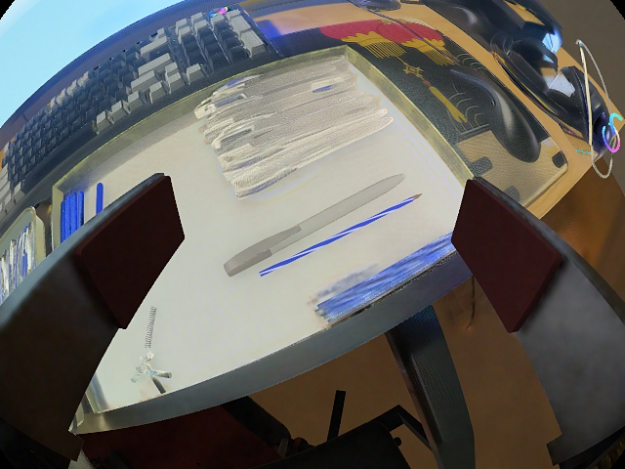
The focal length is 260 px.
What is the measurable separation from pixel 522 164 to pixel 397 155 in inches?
5.22

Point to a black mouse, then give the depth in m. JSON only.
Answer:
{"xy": [513, 124], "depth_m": 0.172}

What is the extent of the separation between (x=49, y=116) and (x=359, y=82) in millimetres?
355

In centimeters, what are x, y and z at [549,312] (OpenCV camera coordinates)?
(5.0, 1.6, 3.7)

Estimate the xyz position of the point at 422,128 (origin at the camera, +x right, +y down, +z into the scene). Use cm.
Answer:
(8.8, -8.5, 18.6)

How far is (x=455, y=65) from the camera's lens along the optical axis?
227mm

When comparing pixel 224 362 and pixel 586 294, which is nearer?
pixel 586 294

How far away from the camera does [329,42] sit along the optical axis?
0.765 feet

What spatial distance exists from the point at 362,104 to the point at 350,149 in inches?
1.73

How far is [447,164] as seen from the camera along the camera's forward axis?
17.5 cm

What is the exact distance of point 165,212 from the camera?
0.070 metres

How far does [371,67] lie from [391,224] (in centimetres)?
14.5

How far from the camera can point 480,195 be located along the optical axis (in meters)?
0.063

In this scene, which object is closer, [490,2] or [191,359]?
[191,359]

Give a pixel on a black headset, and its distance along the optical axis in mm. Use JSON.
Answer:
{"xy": [556, 95], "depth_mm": 199}

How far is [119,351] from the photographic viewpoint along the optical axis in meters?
0.130

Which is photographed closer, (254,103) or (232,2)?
(254,103)

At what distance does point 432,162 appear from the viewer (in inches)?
6.89

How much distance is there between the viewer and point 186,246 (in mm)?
154
